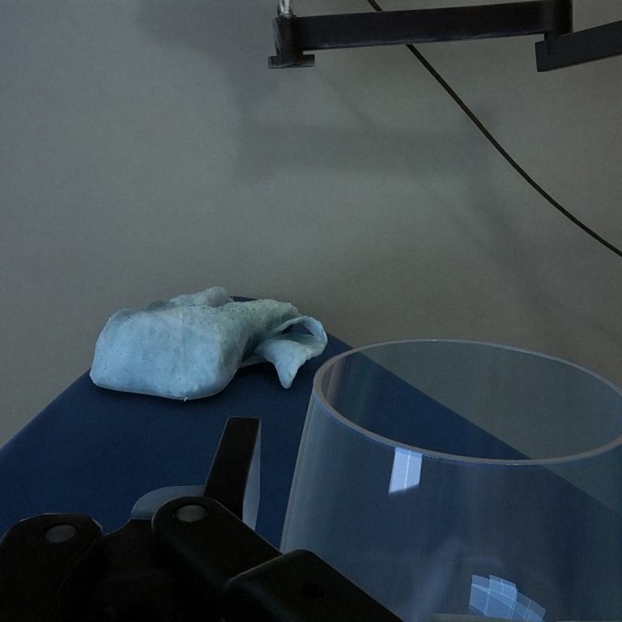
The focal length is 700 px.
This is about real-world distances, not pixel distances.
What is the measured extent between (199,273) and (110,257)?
8.6cm

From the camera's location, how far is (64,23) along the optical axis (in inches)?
24.31

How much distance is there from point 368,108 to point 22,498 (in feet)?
1.668

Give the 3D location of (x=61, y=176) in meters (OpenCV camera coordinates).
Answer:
(-0.231, -0.124, 0.646)

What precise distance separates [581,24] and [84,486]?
67.4 centimetres

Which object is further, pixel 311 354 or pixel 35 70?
pixel 35 70

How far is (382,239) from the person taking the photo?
734mm

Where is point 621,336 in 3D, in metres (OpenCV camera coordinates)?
(0.369, 0.030, 0.833)

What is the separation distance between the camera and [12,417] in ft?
2.254

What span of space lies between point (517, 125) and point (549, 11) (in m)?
0.169

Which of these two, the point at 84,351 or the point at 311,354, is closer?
the point at 311,354

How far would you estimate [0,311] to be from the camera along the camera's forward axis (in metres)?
0.661

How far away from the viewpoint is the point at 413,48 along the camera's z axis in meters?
0.616

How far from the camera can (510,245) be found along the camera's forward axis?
770 mm

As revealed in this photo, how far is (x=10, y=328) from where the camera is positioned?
667mm

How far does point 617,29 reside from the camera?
54.8 centimetres

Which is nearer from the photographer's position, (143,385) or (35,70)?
(143,385)

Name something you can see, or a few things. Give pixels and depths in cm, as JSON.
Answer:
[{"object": "cloth", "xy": [182, 328], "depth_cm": 41.7}]
